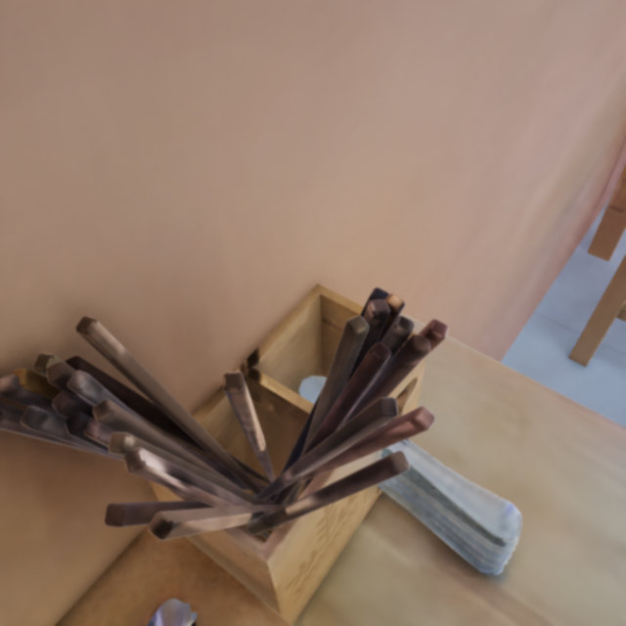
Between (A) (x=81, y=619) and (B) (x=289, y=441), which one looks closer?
(A) (x=81, y=619)

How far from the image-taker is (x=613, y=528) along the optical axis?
1.493 ft

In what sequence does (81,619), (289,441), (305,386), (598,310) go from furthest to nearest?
1. (598,310)
2. (305,386)
3. (289,441)
4. (81,619)

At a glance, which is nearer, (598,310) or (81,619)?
(81,619)

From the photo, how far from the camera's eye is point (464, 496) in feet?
1.275

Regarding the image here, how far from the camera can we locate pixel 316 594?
43.1 cm

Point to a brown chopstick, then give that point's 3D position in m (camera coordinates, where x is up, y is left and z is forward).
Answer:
(140, 378), at (-0.027, 0.072, 0.260)

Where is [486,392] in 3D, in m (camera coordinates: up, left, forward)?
(-0.069, -0.149, 0.533)

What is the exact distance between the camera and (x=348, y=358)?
0.240 m

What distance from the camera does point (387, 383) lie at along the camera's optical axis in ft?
0.834

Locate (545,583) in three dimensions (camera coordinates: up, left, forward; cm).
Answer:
(-18.8, -16.2, 43.2)

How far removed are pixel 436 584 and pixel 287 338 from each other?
0.204 meters

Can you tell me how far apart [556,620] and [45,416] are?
1.207 feet

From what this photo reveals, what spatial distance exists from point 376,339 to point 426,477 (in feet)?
0.601

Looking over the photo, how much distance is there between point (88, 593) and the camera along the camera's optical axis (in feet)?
1.158

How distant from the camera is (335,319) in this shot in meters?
0.423

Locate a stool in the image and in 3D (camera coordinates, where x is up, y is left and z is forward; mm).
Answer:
[585,345], at (-75, -620, 1410)

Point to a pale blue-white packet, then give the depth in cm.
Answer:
[466,499], 38.7 cm

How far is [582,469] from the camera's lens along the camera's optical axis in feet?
1.592

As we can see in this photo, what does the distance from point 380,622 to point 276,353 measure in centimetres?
19.6
